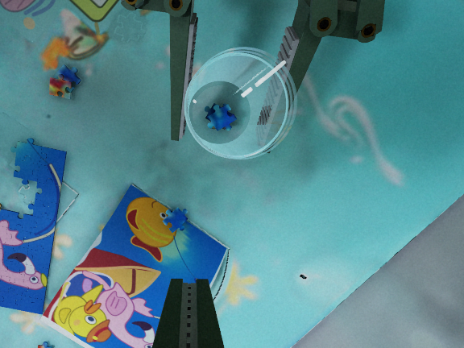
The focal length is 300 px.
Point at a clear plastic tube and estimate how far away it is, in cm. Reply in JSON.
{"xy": [252, 84], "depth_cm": 19.1}
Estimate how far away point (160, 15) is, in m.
0.234
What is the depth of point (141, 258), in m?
0.248
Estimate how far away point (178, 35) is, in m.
0.145
